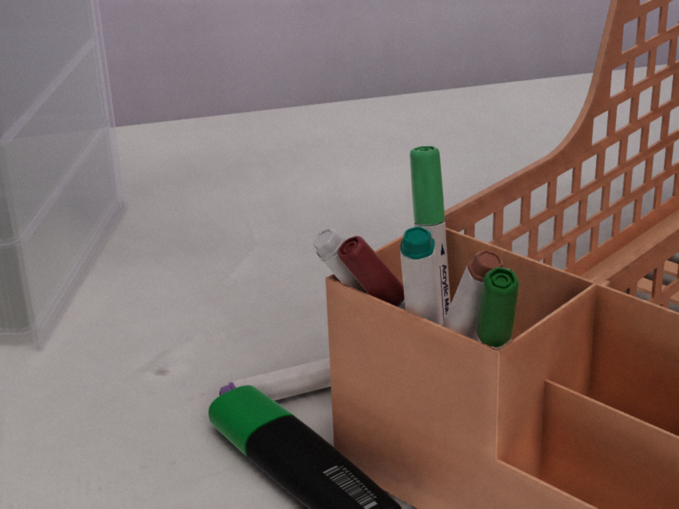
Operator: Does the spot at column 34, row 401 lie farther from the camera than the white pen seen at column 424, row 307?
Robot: Yes
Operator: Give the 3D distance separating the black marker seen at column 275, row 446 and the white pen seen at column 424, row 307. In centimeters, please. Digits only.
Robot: 10.0
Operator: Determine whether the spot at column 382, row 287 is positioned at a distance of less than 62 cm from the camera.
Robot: Yes
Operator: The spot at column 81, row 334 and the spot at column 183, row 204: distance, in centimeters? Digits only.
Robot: 15.0
